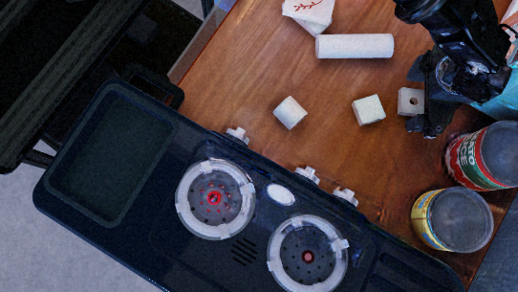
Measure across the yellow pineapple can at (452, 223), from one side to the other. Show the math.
True size: about 6.5 cm
Opposite edges: (452, 186), (452, 251)
Size in pixels = 251 - 186 = 65 px
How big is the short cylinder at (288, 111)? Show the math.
True size: about 3.1 cm
Opposite edges: (281, 103), (298, 122)
Size in pixels = sqrt((298 - 281)^2 + (122 - 103)^2) = 25 px
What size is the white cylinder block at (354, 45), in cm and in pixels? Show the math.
True size: about 9.3 cm
Opposite edges: (315, 45), (393, 45)
Size in pixels = 393 - 315 = 78 px
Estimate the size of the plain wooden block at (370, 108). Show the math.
True size: about 3.3 cm
Opposite edges: (355, 114), (382, 105)
Size in pixels = sqrt((382 - 355)^2 + (114 - 105)^2) = 28 px
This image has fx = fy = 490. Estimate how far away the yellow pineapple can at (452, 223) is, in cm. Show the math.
Distance from the camera = focal length * true size / size in pixels = 490 * 6.5 / 65 = 49.0 cm
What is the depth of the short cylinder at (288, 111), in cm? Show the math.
Distance from the camera = focal length * true size / size in pixels = 490 * 3.1 / 25 = 60.8 cm
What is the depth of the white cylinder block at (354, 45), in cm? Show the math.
Distance from the camera = focal length * true size / size in pixels = 490 * 9.3 / 78 = 58.4 cm
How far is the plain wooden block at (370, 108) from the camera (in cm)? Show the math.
Distance from the camera = focal length * true size / size in pixels = 490 * 3.3 / 28 = 57.8 cm
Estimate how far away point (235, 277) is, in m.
0.524
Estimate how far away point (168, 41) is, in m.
1.201
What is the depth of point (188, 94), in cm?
62.4
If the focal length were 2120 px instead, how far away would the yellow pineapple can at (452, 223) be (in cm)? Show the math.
Distance from the camera = focal length * true size / size in pixels = 2120 * 6.5 / 65 = 212.0 cm
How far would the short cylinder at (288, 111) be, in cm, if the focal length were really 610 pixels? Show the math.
Distance from the camera = focal length * true size / size in pixels = 610 * 3.1 / 25 = 75.6 cm
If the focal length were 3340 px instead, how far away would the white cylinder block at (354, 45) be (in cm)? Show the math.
Distance from the camera = focal length * true size / size in pixels = 3340 * 9.3 / 78 = 398.2 cm
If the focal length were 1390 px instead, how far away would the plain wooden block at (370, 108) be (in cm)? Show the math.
Distance from the camera = focal length * true size / size in pixels = 1390 * 3.3 / 28 = 163.8 cm
